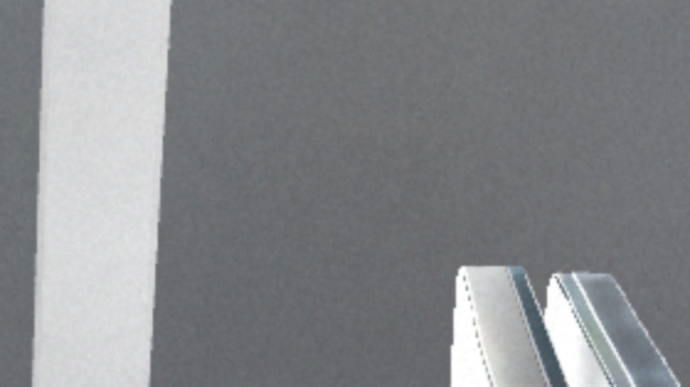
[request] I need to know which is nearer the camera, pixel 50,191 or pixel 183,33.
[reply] Pixel 50,191, by the look of it.
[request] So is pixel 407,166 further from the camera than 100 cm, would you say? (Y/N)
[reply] Y.
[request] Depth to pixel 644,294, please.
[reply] I'd say 196 cm.
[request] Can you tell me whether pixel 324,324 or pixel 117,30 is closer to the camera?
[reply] Pixel 117,30, I think.
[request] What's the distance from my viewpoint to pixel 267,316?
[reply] That's 189 cm.
